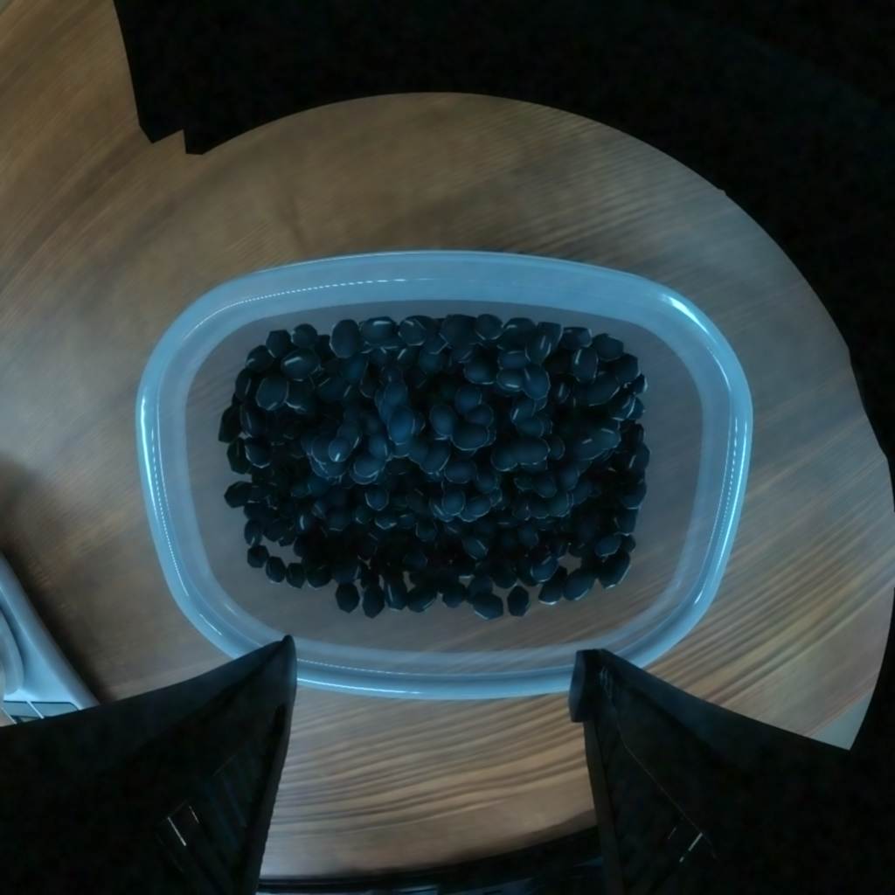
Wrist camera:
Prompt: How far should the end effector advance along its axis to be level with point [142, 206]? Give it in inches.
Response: ~3.7 inches

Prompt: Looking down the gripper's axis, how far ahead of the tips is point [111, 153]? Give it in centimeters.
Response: ~9.3 centimeters

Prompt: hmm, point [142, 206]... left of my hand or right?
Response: left

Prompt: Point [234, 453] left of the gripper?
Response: yes

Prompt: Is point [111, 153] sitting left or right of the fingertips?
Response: left

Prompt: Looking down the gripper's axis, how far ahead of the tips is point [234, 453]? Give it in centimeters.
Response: ~4.9 centimeters

